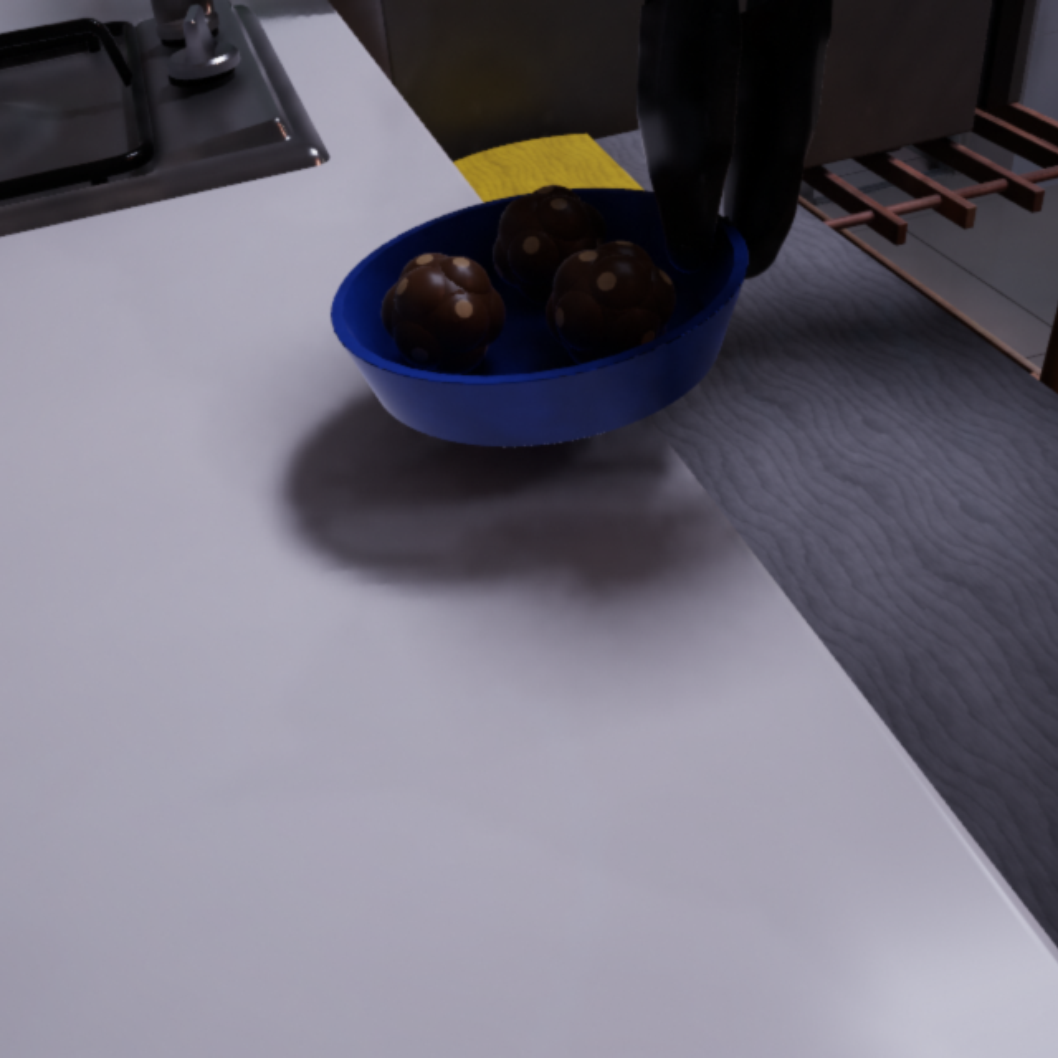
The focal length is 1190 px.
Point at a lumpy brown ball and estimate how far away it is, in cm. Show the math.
Pixel: (425, 300)
Edge pixels: (409, 361), (478, 264)
Size in the image = sqrt((478 - 409)^2 + (361 - 264)^2) = 119 px
True size ≈ 2.9 cm
Depth = focal length * true size / size in the image = 1190 * 2.9 / 119 = 29.0 cm
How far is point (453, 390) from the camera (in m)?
0.269
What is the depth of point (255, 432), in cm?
34.7
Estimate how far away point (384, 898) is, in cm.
21.4
